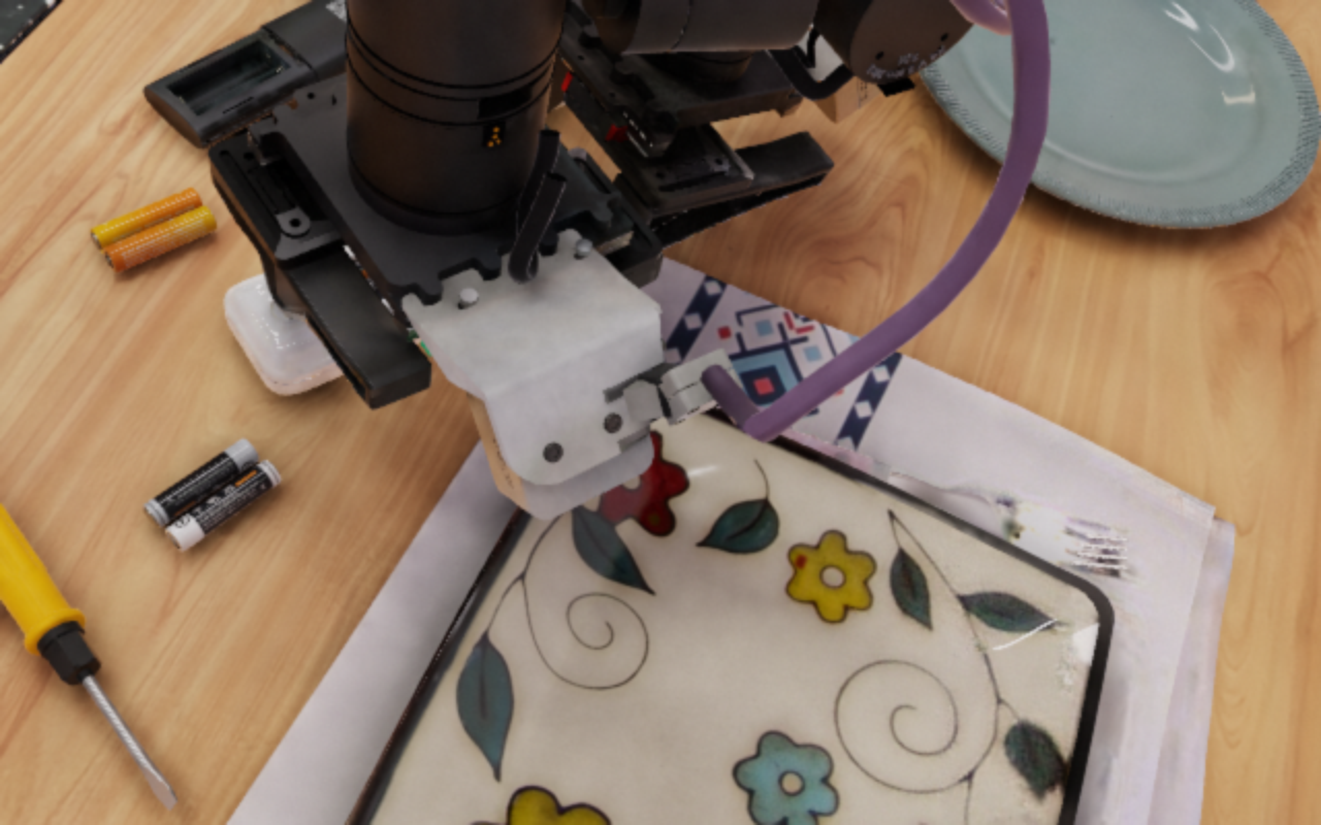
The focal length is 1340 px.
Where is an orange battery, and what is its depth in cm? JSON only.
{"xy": [147, 215], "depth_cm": 52.5}
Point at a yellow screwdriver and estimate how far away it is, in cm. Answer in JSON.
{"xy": [36, 617], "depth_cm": 42.7}
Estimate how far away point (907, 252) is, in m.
0.606
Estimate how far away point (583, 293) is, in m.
0.385
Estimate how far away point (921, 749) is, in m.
0.465
